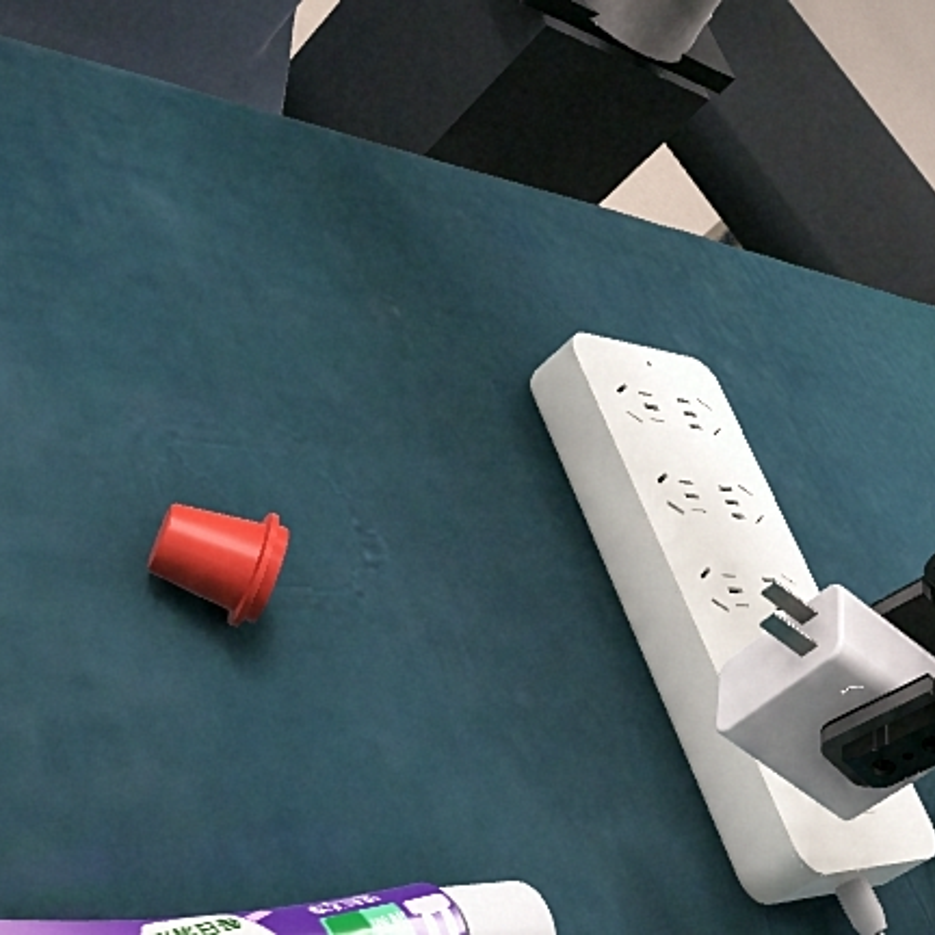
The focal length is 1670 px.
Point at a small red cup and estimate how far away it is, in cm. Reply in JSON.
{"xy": [187, 540], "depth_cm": 46.0}
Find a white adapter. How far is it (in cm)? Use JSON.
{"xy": [786, 717], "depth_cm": 45.6}
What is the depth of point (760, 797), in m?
0.568
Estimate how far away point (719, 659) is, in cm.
59.1
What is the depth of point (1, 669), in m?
0.419
